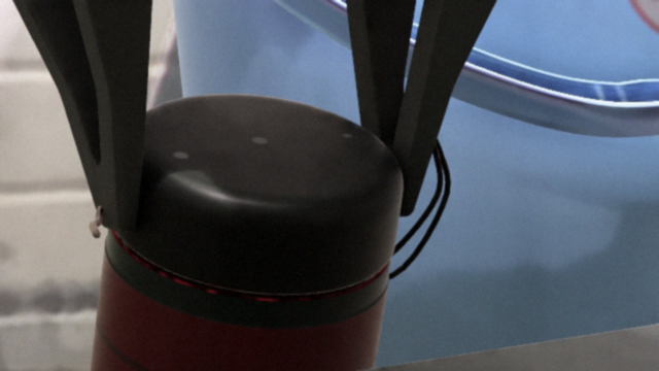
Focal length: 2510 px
> Need the farther of the spot at pixel <35, 114> and the spot at pixel <41, 20> from the camera. Tell me briefly.
My answer is the spot at pixel <35, 114>.
> Need the farther of the spot at pixel <337, 282> and the spot at pixel <390, 288> from the camera. Tell me briefly.
My answer is the spot at pixel <390, 288>.
> Need the farther of the spot at pixel <627, 87> and the spot at pixel <120, 250> from the camera. Tell me briefly.
My answer is the spot at pixel <627, 87>.
